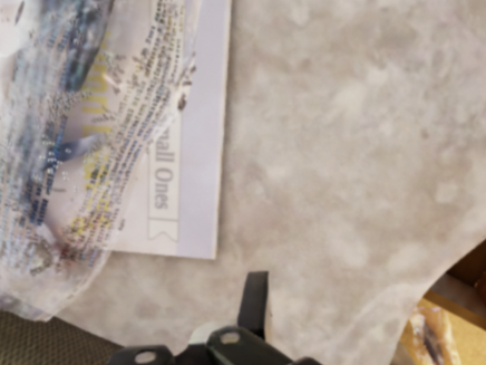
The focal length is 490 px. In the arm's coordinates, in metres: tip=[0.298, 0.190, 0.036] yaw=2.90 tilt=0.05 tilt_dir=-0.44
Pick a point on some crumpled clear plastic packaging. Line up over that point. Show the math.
Crumpled clear plastic packaging: pixel (120, 36)
Spot straight below the gripper: (365, 206)
Error right in the picture ≈ -0.098 m
Error up in the picture ≈ 0.084 m
Picture right, in the arm's axes = (cos(yaw), sin(yaw)) = (cos(2.90), sin(2.90)) = (-0.971, 0.239)
Picture up, in the arm's axes = (-sin(yaw), cos(yaw)) = (-0.239, -0.971)
Move = error right × picture right + error up × picture up = -0.098 × (-0.971, 0.239) + 0.084 × (-0.239, -0.971) = (0.075, -0.105) m
New position = tip + move = (0.298, 0.190) + (0.075, -0.105) = (0.373, 0.085) m
Length of the move = √(0.075² + (-0.105)²) = 0.129 m
Lined up already (within 0.02 m)? 0.129 ≥ 0.02, so no
